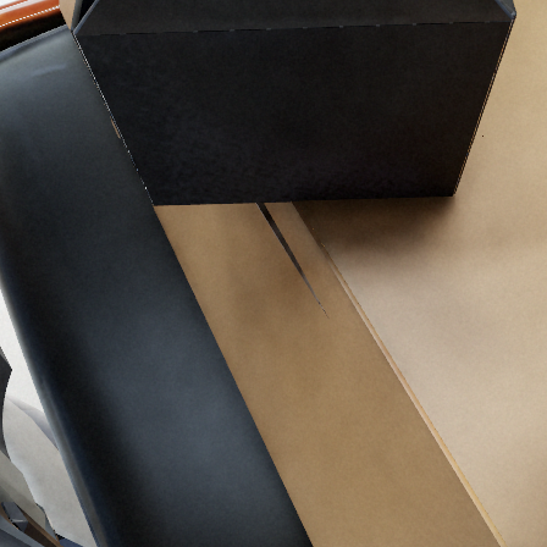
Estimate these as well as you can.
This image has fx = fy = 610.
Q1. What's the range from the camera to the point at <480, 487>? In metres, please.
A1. 0.148 m

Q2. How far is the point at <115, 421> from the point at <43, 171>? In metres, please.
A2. 0.145 m

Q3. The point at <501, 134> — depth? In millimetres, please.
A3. 196 mm

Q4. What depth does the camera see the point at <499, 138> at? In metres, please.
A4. 0.195 m

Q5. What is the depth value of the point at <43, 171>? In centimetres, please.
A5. 33.2 cm

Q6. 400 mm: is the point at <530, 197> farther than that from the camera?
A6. no

